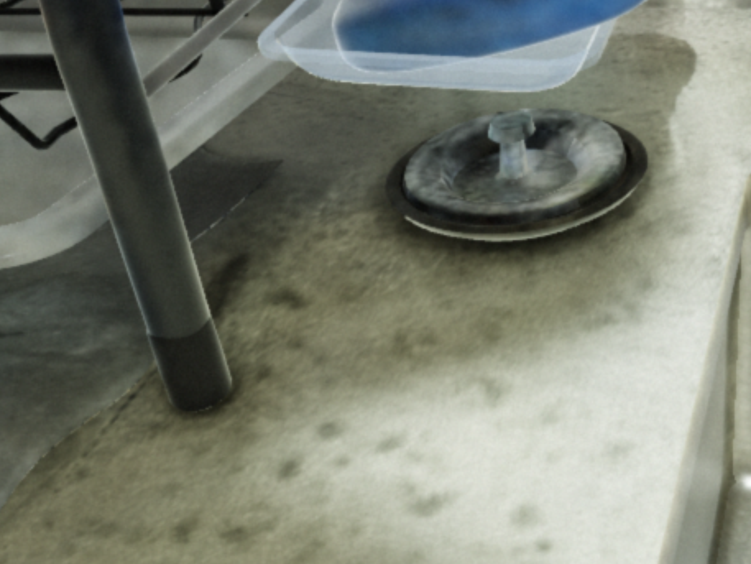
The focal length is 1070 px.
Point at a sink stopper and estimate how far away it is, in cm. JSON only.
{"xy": [571, 168], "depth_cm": 34.2}
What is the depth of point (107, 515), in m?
0.245
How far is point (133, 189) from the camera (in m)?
0.232
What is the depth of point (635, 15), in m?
0.453
